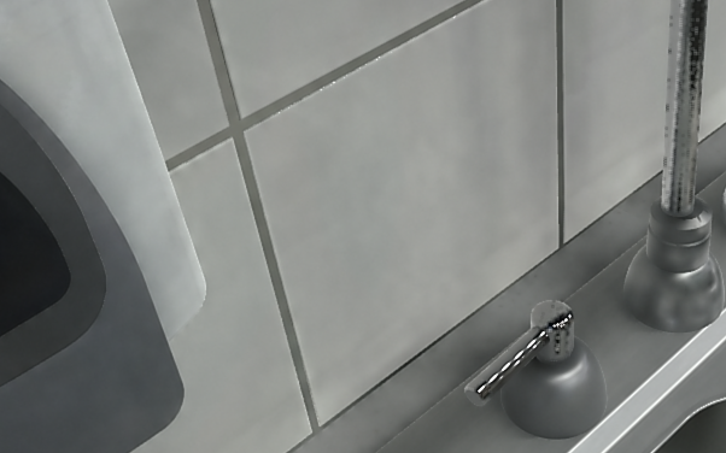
Please determine how far apart the dispenser at (31, 348) and the faucet handle at (540, 342) are.
[A] 47.5 cm
[B] 132.4 cm
[C] 79.3 cm
[D] 28.5 cm
=> D
how about the faucet handle at (540, 342), is it farther than 20 cm from the camera
[A] Yes
[B] No
=> A
What's the depth of the dispenser at (31, 348) in this frame?
[A] 22.5 cm
[B] 42.5 cm
=> A
Is the gap between the camera and the point at (135, 109) smaller than 30 cm?
[A] Yes
[B] No
=> A
is the point at (521, 443) closer than 60 cm to the camera
[A] Yes
[B] No
=> A
Give me the depth of the point at (622, 451).
[A] 10.9 cm
[B] 22.9 cm
[C] 48.0 cm
[D] 100.6 cm
=> C
When you look at this picture and think about how far things are from the camera, which would you say is nearer, the point at (268, 248) or the point at (57, 98)?
[A] the point at (268, 248)
[B] the point at (57, 98)
=> B
How far away from the viewer does the point at (649, 315) sit?
[A] 100.6 cm
[B] 52.5 cm
[C] 192.6 cm
[D] 368.9 cm
=> B
